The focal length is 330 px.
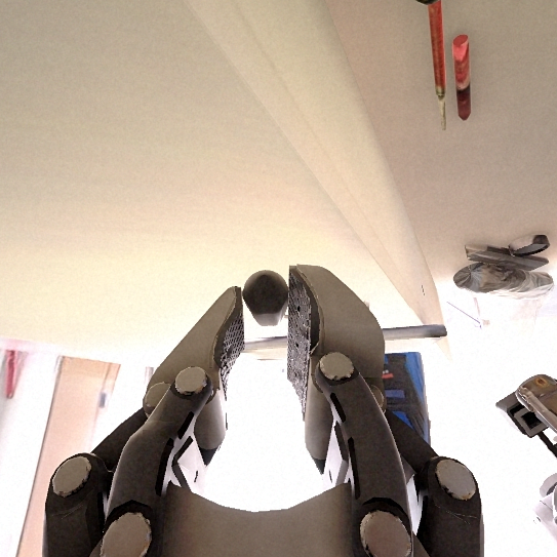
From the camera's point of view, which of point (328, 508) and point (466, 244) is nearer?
point (328, 508)

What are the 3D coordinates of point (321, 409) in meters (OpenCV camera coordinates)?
(0.011, 0.034, 0.086)

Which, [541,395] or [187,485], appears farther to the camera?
[541,395]

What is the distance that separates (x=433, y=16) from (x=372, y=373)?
0.570 ft

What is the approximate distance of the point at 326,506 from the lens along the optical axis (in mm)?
65

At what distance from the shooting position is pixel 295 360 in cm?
12.2

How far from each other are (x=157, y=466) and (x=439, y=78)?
8.98 inches

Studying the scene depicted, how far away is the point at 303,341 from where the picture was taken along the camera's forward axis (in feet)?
0.35

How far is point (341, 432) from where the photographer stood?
2.88 inches

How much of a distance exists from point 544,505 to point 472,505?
20.92 inches

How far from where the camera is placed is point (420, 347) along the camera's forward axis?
0.29m

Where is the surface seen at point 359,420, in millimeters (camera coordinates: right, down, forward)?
(17, 29, 70)

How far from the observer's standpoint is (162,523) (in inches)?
2.36

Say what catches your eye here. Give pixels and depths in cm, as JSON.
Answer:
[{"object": "black elongated pod", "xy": [271, 308], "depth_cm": 12.6}, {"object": "clear plastic bag", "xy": [493, 304], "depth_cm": 51.4}, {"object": "small red rod", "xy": [465, 84], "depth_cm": 22.1}, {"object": "black utility knife", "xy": [526, 264], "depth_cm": 51.5}]

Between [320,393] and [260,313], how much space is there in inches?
2.03

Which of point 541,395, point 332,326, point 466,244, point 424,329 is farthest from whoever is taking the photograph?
point 466,244

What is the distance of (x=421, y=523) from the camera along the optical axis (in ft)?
0.24

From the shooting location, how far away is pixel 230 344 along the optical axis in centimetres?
11.1
